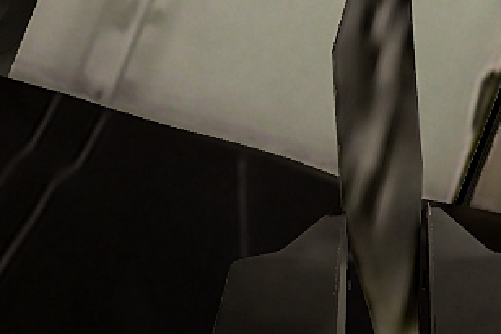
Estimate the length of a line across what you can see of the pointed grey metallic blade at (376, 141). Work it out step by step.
Actual size ≈ 1.2 cm
Opposite edges: (337, 144), (421, 139)
Size in pixels = √((421 − 337)² + (144 − 139)²) = 84 px
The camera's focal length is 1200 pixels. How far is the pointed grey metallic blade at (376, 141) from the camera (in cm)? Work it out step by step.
Depth = focal length × actual size ÷ size in pixels = 1200 × 1.2 ÷ 84 = 17.1 cm
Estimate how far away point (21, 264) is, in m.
0.302
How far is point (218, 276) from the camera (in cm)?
30.5
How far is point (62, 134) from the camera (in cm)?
30.7
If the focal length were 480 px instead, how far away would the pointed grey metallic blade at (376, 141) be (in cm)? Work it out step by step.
Depth = focal length × actual size ÷ size in pixels = 480 × 1.2 ÷ 84 = 6.9 cm
